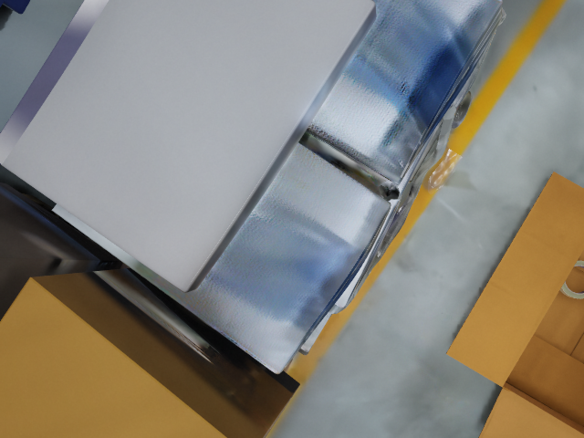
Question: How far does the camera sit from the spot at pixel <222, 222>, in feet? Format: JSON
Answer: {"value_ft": 5}

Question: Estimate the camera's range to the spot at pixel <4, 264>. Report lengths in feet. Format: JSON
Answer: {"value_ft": 5}

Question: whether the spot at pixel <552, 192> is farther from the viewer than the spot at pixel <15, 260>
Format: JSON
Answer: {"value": true}

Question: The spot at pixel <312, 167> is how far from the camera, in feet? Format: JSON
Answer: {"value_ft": 5}

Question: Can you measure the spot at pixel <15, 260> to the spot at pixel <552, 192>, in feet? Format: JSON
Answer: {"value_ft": 4}

